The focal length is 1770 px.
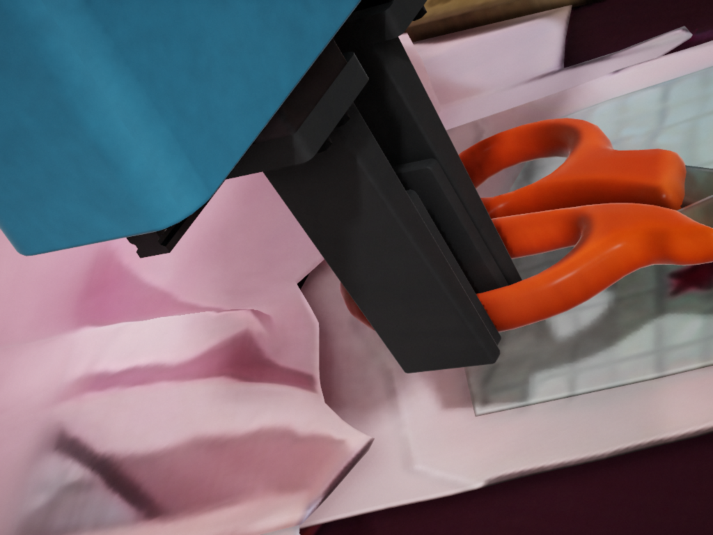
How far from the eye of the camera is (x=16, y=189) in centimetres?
29.8

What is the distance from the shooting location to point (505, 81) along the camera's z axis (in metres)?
0.534

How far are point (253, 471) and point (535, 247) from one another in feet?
0.277

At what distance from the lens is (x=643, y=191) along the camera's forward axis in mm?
375

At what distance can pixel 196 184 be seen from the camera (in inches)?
11.32

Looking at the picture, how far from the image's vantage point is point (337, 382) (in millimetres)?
447

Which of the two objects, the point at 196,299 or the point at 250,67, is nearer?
the point at 250,67

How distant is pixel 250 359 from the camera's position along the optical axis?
0.443m

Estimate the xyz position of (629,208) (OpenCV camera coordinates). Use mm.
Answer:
(57, -12, 371)

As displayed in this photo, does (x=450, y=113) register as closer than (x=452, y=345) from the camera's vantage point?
No

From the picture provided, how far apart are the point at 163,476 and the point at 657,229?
0.139 metres

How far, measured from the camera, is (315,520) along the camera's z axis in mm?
407

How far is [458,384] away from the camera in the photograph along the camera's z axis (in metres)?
0.423

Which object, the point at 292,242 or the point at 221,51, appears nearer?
the point at 221,51

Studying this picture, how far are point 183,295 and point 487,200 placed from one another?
4.71 inches

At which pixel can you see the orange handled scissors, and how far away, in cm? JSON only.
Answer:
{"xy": [666, 198], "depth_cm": 37.1}

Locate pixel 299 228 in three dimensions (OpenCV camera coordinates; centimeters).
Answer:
(-1.6, -1.1, 50.3)
